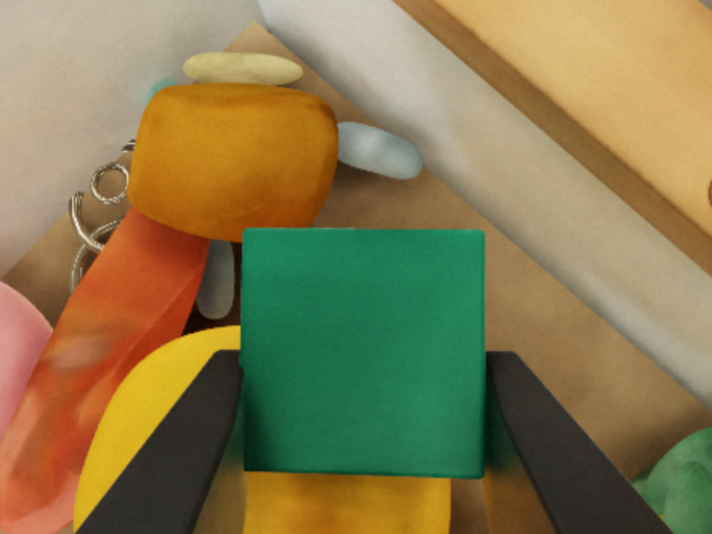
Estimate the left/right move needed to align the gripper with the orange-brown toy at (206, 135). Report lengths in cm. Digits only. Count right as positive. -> -2.7
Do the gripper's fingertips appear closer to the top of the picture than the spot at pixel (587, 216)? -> no
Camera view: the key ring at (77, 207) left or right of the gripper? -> left
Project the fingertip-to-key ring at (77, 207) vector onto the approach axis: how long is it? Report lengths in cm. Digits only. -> 9.3
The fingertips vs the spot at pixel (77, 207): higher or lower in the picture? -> lower
